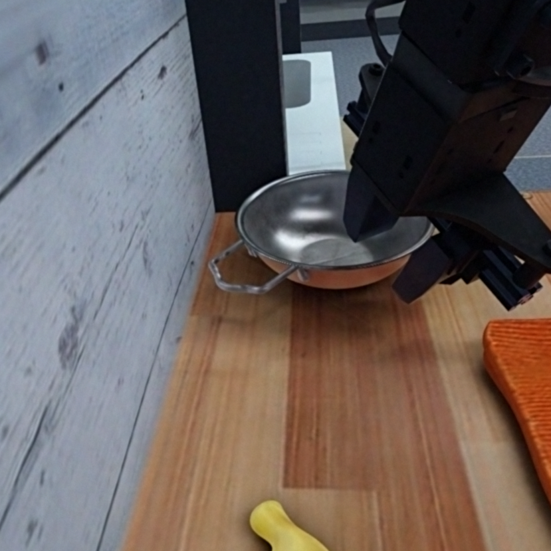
How far off is the surface at (497,294) from the surface at (506,440)? Reply in plain English.
The surface at (506,440) and the surface at (497,294) sit about 0.051 m from each other.
Along the viewing direction, how far away is the surface at (401,518)? Reply in plain English.
Relative to the camera, the surface at (401,518) sits at a depth of 0.175 m.
From the camera's viewpoint, is the surface at (504,392) closer in than the surface at (461,534)? Write 1 for yes and 0 for no.
0
How far does the camera sit from the surface at (506,440)? Reply in plain English.
The camera sees the surface at (506,440) at a depth of 0.196 m.
The surface at (523,152) is it farther from camera than the surface at (497,294)? Write 1 for yes and 0 for no.
1
